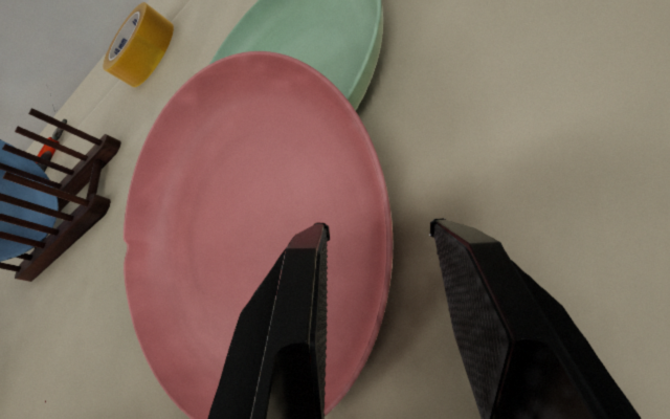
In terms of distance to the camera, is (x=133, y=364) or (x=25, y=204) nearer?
(x=133, y=364)

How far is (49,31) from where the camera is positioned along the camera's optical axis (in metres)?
0.743

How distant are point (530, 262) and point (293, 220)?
0.364ft

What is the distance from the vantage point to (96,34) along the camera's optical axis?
76.1 centimetres

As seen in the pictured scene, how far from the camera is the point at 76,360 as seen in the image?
352 millimetres

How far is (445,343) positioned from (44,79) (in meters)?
1.010

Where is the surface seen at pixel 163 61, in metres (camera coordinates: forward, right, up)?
(0.518, -0.235, 0.203)

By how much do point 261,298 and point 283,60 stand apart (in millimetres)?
135

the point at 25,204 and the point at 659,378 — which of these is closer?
the point at 659,378

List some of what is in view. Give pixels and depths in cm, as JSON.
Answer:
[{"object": "wooden dish rack", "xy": [68, 232], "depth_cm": 45.5}, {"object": "yellow tape roll", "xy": [127, 63], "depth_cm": 51.2}]

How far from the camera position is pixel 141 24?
1.644 feet

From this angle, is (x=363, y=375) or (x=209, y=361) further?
(x=209, y=361)

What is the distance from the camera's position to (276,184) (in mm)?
206

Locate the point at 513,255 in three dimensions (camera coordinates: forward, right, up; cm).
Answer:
(14.9, 7.1, -1.8)

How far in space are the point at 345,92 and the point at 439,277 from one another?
13.4cm

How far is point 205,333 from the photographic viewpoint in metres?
0.231

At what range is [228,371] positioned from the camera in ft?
0.201

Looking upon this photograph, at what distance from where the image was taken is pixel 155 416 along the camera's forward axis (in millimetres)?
251
